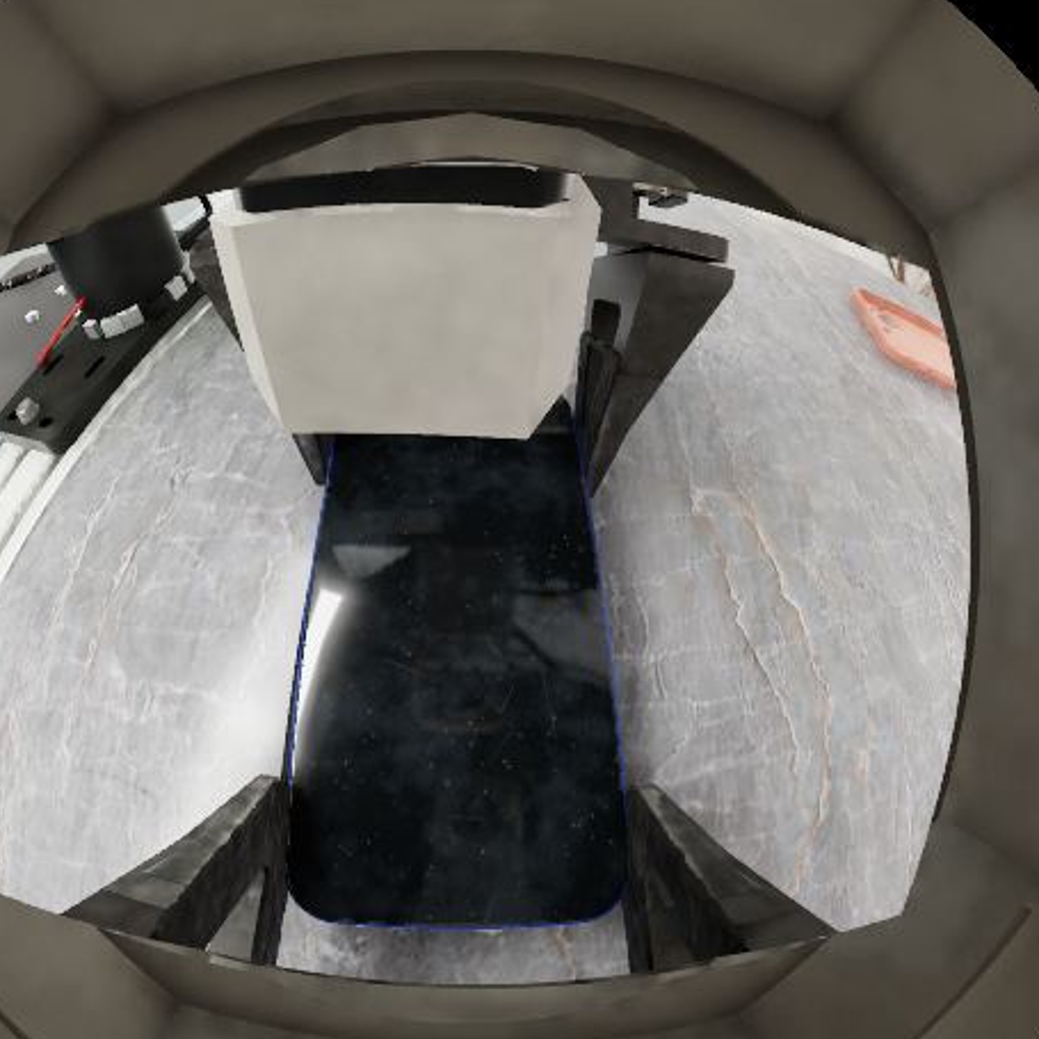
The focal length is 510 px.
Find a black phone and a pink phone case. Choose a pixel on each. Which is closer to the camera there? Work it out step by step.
Black phone: pixel (421, 560), depth ≈ 12.4 cm
Pink phone case: pixel (916, 339), depth ≈ 22.8 cm
Depths: 12.4 < 22.8
Answer: black phone
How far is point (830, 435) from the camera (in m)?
0.18
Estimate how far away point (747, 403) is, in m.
0.18
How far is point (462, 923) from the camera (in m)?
0.08
